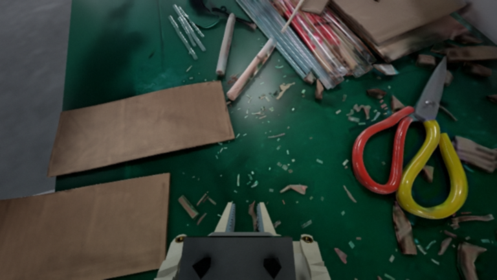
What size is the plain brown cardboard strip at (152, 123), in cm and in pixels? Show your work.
Actual span ≈ 22.7 cm
Endpoints: (53, 145), (227, 108)
Span in the image = √((227 − 53)² + (145 − 108)²) = 178 px
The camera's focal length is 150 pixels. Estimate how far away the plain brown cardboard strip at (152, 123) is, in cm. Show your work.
Distance = focal length × actual span ÷ span in the image = 150 × 22.7 ÷ 178 = 19.1 cm
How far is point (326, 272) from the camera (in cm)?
7.1
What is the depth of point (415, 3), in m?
0.25
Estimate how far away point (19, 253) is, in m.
0.16
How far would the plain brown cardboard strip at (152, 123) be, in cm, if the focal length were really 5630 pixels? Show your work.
Distance = focal length × actual span ÷ span in the image = 5630 × 22.7 ÷ 178 = 718.0 cm
